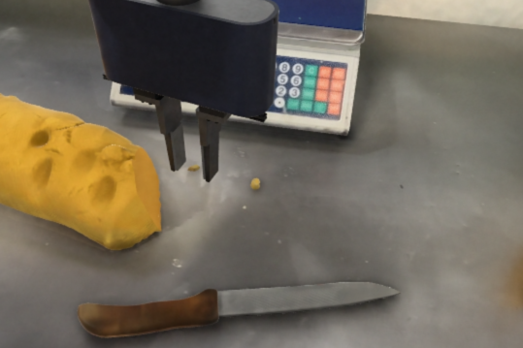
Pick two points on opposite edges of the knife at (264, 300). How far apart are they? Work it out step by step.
Actual span ≈ 29.7 cm
Edge pixels: (80, 323), (386, 286)
Span in pixels = √((386 − 80)² + (323 − 286)²) = 308 px
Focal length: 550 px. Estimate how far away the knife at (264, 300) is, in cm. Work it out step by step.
Distance = focal length × actual span / span in pixels = 550 × 29.7 / 308 = 53.0 cm
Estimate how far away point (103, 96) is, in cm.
77.9
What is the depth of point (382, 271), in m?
0.582
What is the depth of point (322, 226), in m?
0.624
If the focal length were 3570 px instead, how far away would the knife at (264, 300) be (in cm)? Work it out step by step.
Distance = focal length × actual span / span in pixels = 3570 × 29.7 / 308 = 344.2 cm
